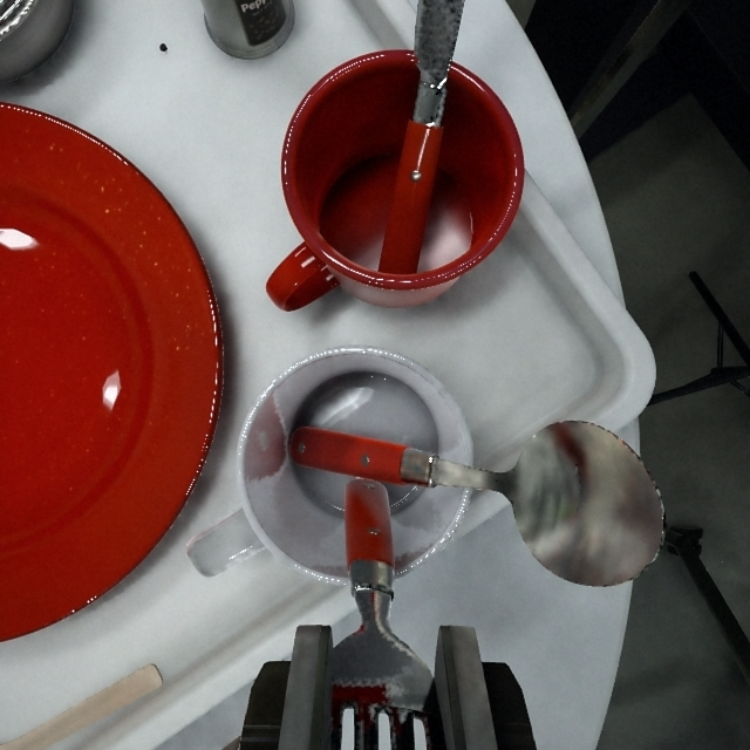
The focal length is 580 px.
Estimate the sideways and vertical offset of the wooden spoon near x=145, y=675 from the gripper's line of sight.
a: left by 11 cm / up by 16 cm
b: right by 11 cm / up by 16 cm
c: right by 11 cm / down by 16 cm
d: left by 11 cm / down by 16 cm

d

Determine whether the gripper is lined up with the knife near x=399, y=253 to a tolerance of 1 cm.
a: Yes
b: No

b

Compute the distance along the gripper's forward axis from the finger tips to the knife near x=399, y=253.
a: 80 cm
b: 19 cm
c: 49 cm
d: 30 cm

b

Tool tip moves 20 cm along its heading. Still short of the wooden spoon near x=145, y=675 afterwards?
a: Yes
b: No

b

Compared with the jaws, is the steel spoon near x=574, y=502 on the left or the right?
a: right
b: left

a

Question for the scene: gripper goes 6.8 cm ahead in its facing direction — is the steel spoon near x=574, y=502 still beyond it?
a: Yes
b: No

b

